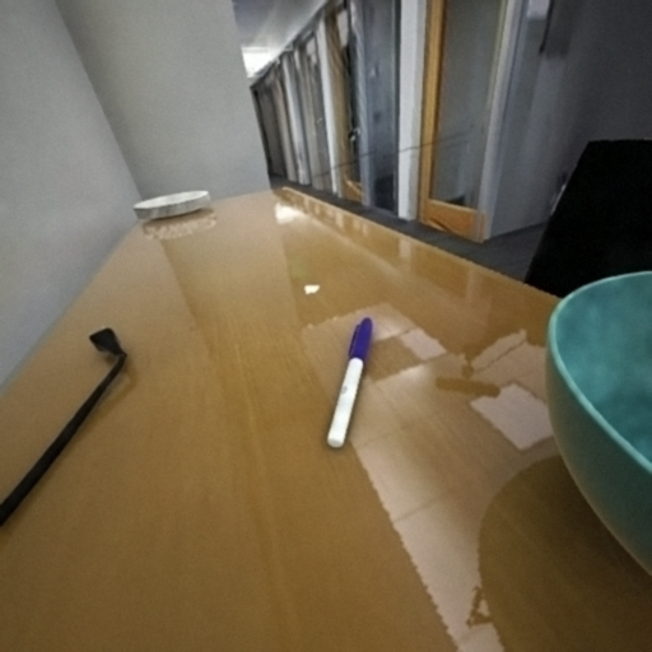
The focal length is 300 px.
<question>What's the camera's distance to the black power cord @ [106, 343], in millimeters?</question>
<answer>around 300 mm</answer>
<question>When you look at this photo, can you tell me which of the two, the round disc @ [154, 204] or point [443, 608], is positioned farther away from the camera that took it?</question>
<answer>the round disc @ [154, 204]</answer>
<question>Find how much deeper point [69, 204] is than point [549, 274] in this image. I need it in millimeters.</question>
<answer>around 307 mm</answer>
<question>From the camera's point of view, which is nearer: point [399, 534] or point [246, 241]?</question>
<answer>point [399, 534]</answer>
<question>Okay, point [423, 390] versus point [456, 577]: which one's closer to the camera?</question>
<answer>point [456, 577]</answer>
